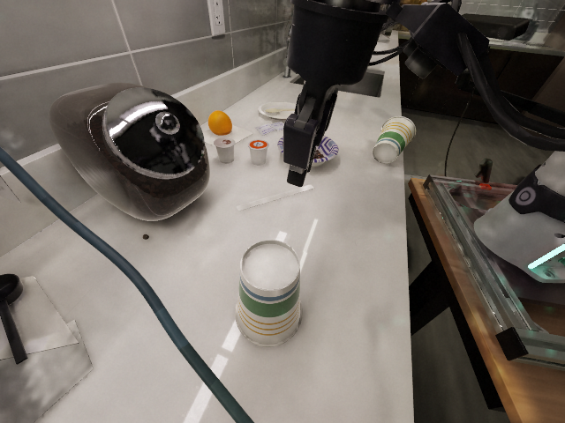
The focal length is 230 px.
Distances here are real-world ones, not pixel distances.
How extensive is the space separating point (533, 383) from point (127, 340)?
0.568 meters

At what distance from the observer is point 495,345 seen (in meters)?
0.372

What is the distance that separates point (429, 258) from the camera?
57.06 inches

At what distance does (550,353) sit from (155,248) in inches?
24.11

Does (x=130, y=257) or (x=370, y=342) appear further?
(x=130, y=257)

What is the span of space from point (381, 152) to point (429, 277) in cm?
37.7

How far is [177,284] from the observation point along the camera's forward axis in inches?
12.85

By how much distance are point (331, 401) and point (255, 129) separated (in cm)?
64.8

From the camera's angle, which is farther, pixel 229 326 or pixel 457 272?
pixel 457 272

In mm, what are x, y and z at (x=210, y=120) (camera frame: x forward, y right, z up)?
(621, -195, 248)

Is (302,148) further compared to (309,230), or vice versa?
(309,230)

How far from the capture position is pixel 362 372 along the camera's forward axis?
0.262 m

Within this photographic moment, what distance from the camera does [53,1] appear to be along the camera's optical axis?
33.1 centimetres

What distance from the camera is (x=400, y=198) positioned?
1.614 feet

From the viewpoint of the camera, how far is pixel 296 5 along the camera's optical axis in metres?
0.181

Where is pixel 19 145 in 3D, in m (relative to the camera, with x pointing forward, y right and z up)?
(0.340, -0.391, 0.098)

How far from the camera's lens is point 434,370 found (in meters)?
1.013
